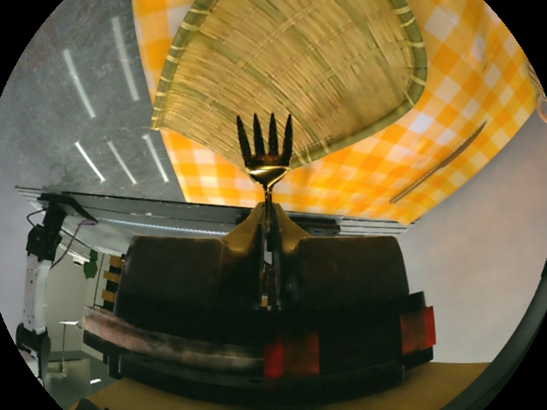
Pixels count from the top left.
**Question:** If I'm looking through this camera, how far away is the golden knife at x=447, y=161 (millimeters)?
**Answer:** 211 millimeters

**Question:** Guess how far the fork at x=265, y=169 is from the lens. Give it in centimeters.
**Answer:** 10.8 centimeters

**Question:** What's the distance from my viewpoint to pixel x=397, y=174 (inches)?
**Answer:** 9.8 inches

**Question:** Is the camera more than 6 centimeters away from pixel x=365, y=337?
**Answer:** Nope

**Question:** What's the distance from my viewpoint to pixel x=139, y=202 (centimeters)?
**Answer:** 33.3 centimeters

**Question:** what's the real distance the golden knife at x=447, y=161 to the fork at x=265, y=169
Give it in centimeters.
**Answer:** 27.9 centimeters

